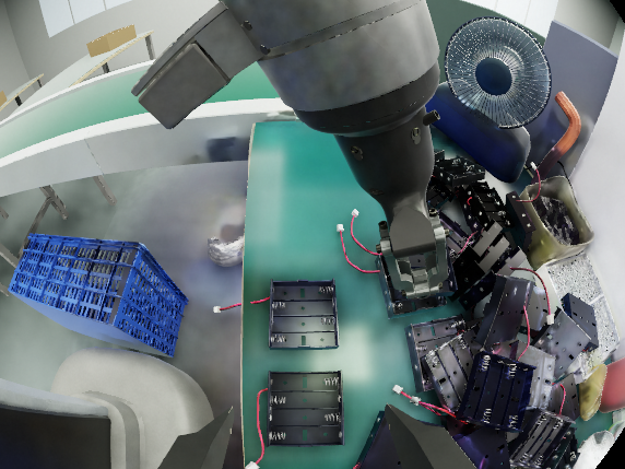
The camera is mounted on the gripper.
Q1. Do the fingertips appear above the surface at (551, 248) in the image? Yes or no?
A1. no

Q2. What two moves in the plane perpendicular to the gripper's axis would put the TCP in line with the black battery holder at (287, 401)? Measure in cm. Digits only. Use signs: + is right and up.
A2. [-1.2, -5.1]

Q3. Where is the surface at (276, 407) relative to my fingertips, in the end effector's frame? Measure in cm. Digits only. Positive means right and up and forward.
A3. [-2.1, -5.5, 8.3]

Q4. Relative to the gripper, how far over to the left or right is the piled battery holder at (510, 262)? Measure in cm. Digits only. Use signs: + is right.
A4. 19.3

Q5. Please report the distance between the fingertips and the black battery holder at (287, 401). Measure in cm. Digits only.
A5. 10.1

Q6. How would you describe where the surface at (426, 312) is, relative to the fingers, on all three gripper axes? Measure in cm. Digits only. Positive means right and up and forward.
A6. [12.2, 1.0, 12.8]

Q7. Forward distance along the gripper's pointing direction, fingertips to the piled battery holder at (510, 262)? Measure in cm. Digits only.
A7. 8.3

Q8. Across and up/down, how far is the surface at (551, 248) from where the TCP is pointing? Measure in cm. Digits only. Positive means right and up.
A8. [30.9, 6.5]

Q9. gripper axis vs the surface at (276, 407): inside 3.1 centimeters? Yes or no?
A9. no

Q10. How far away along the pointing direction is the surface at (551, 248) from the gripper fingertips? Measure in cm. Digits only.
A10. 11.4

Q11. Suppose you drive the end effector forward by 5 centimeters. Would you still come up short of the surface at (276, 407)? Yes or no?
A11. yes

